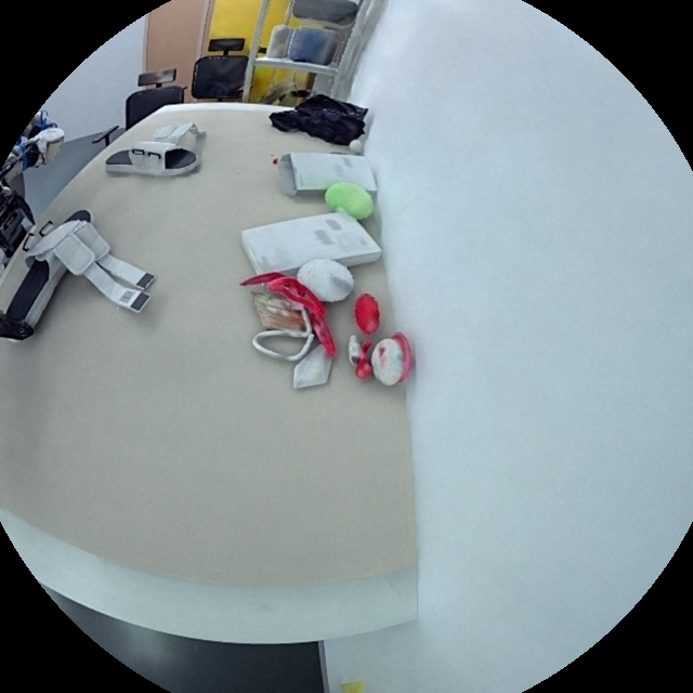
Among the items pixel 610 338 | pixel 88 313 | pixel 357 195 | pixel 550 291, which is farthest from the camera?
pixel 357 195

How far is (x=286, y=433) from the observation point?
269mm

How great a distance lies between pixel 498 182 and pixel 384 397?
10.55 inches

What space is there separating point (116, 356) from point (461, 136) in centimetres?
48.4

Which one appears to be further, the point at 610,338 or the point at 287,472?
the point at 287,472

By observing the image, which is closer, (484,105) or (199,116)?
(484,105)

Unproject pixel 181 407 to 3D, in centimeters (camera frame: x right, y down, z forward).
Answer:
(-17.7, 6.6, 24.4)

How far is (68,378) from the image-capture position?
201 mm

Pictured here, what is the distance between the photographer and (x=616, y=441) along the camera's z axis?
86mm

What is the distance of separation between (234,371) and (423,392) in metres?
0.215

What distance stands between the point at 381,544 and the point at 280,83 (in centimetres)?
209.5

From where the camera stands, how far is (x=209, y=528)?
0.200 m

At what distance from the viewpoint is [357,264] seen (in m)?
0.405

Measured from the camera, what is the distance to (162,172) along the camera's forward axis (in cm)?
37.4

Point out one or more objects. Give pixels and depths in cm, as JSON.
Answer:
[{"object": "white sandal", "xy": [165, 165], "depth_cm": 37.3}, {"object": "light green ball", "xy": [336, 195], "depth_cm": 41.2}, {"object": "white open box", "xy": [311, 168], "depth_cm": 43.3}, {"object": "white flat box", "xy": [284, 250], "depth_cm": 34.5}, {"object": "black umbrella", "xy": [326, 113], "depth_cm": 54.2}]

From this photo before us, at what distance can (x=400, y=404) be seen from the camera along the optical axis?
323mm

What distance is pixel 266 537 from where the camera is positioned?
0.701ft

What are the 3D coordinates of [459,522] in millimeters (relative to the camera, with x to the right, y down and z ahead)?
(106, 164, 197)
